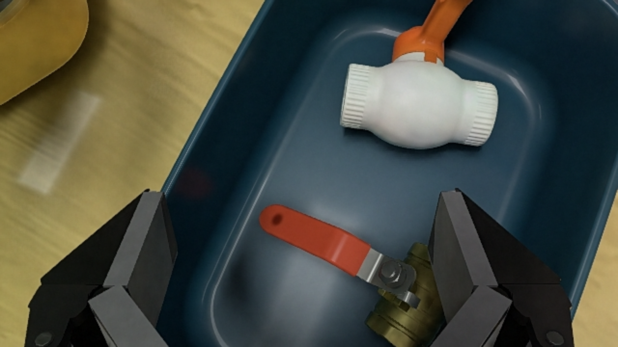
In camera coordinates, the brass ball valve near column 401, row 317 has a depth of 0.209 m.
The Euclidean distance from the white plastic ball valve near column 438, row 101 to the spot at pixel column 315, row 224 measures 0.082 m.
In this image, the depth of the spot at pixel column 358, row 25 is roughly 0.276 m.
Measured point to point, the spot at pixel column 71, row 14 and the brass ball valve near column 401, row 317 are 0.239 m apart.
